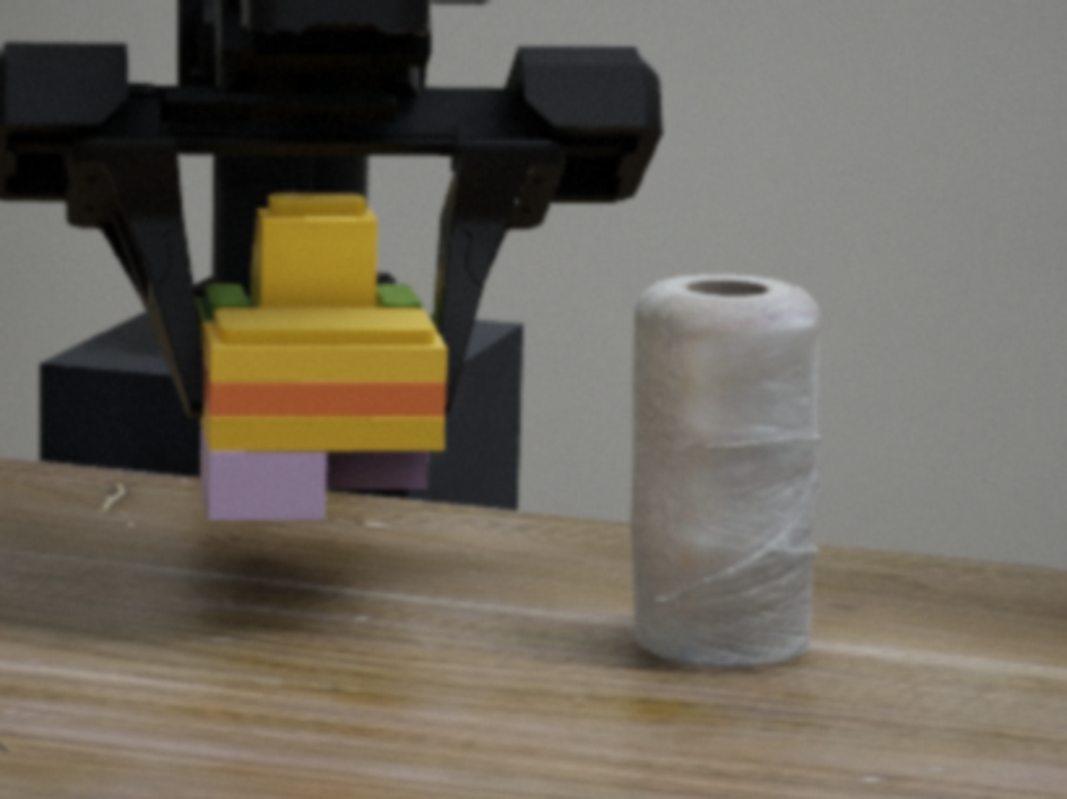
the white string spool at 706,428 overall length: 106 millimeters
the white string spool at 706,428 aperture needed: 51 millimeters
